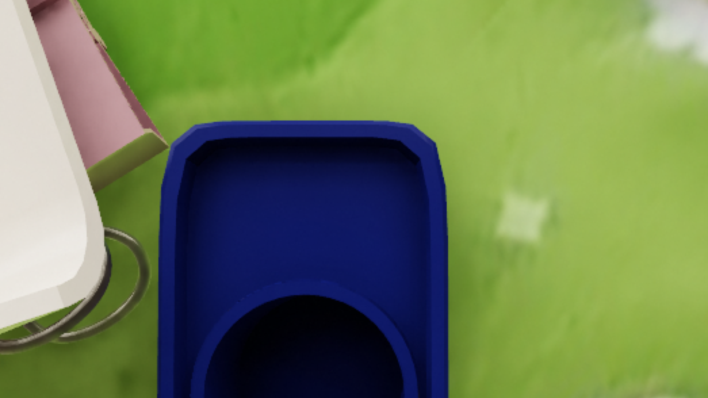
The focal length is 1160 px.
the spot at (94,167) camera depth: 11.7 cm.
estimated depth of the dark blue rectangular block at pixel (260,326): 12.2 cm.
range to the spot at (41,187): 9.9 cm.
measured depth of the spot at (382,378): 12.1 cm.
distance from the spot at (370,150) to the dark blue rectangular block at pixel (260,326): 2.7 cm.
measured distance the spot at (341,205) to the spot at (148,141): 2.7 cm.
